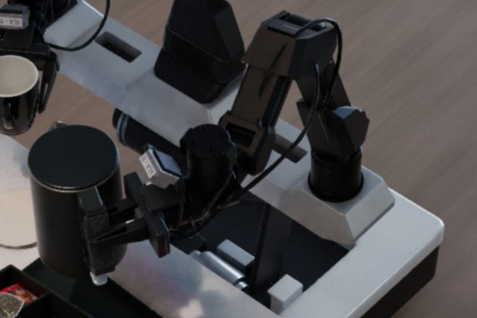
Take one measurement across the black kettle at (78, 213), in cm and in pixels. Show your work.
Physical size: about 21.6 cm
Edges: (69, 123), (85, 278)
Size in the image = sqrt((85 - 69)^2 + (278 - 123)^2) = 156 px
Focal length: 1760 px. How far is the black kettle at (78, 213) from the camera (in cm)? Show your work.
Depth = focal length * physical size / size in the image = 1760 * 21.6 / 156 = 243.7 cm
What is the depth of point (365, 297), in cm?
338.5
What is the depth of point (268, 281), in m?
3.404
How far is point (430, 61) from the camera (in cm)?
409.4
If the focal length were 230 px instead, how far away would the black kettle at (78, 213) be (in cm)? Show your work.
Depth = focal length * physical size / size in the image = 230 * 21.6 / 156 = 31.8 cm
